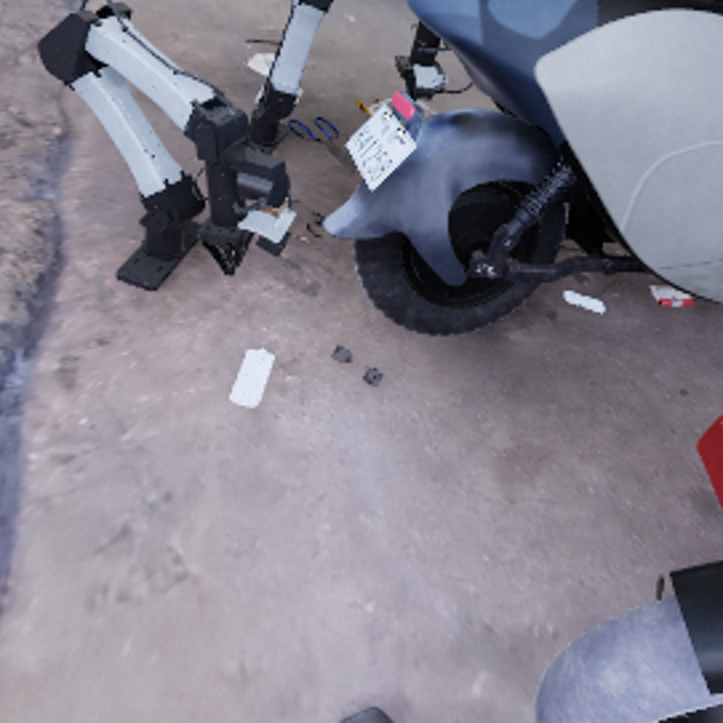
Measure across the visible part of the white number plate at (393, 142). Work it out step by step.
True size ≈ 8.9 cm
Edge pixels: (359, 167), (401, 125)
Size in pixels = √((401 - 359)² + (167 - 125)²) = 59 px
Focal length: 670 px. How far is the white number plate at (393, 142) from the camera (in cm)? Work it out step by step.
Distance from the camera = focal length × true size / size in pixels = 670 × 8.9 / 59 = 101.1 cm
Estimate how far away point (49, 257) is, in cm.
113.4
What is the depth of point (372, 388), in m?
1.099
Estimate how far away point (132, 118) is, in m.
1.035
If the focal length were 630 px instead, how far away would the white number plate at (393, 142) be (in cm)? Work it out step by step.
Distance from the camera = focal length × true size / size in pixels = 630 × 8.9 / 59 = 95.0 cm
